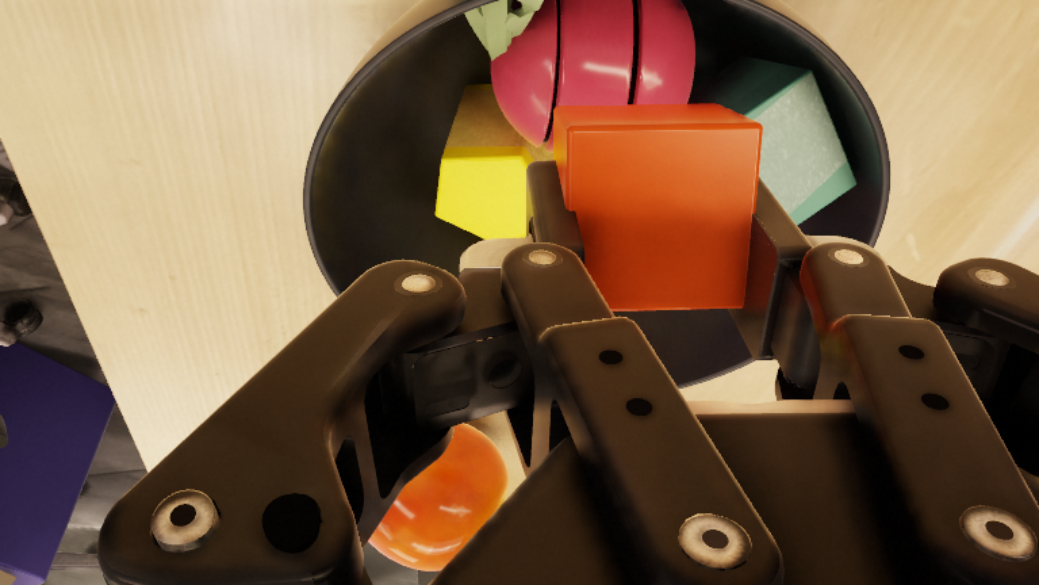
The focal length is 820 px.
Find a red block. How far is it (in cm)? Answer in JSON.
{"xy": [682, 201], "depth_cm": 13.9}
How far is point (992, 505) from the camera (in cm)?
7.3
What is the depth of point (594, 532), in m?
0.078
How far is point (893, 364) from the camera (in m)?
0.091
